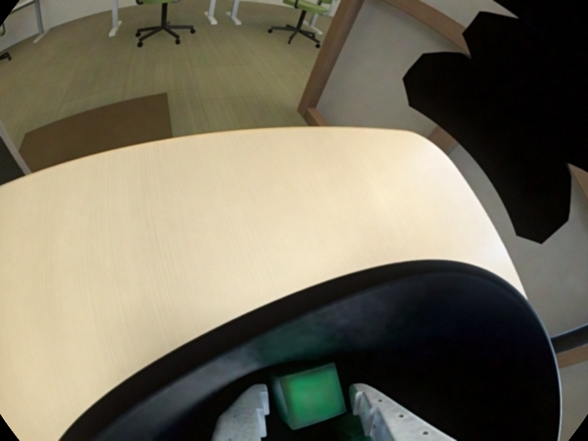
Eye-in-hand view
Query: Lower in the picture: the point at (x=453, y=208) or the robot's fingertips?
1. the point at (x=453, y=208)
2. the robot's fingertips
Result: 2
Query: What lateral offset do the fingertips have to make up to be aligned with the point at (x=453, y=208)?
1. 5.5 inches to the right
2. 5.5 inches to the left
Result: 1
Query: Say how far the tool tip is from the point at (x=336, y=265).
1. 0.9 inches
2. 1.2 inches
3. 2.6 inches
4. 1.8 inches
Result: 3
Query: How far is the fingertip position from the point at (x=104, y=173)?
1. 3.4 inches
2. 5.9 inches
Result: 2
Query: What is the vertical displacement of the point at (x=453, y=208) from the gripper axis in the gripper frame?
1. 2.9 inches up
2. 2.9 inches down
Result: 1
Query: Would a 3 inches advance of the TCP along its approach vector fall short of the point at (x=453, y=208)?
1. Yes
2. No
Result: 1
